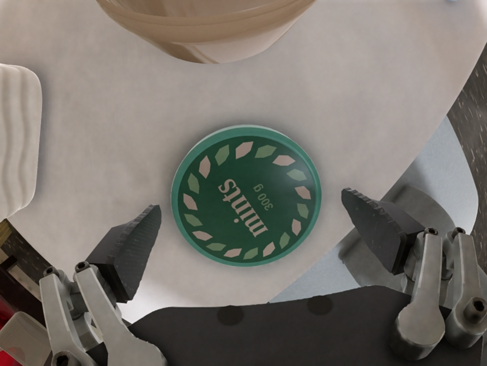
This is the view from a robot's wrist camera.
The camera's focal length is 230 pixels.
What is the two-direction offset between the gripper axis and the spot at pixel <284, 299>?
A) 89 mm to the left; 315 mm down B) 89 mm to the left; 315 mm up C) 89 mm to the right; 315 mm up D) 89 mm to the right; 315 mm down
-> D
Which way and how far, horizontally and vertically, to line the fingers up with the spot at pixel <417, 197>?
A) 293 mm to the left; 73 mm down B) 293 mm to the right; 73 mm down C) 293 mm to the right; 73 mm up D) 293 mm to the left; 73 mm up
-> B
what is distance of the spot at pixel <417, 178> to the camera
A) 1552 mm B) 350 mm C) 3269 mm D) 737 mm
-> B
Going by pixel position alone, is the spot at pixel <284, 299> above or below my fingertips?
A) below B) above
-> A
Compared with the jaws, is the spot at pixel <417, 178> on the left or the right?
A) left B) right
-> B
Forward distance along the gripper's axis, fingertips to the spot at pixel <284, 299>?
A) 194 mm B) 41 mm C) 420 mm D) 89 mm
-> A
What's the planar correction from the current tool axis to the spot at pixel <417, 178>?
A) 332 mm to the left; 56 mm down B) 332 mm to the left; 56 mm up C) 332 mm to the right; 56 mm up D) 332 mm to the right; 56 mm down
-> D
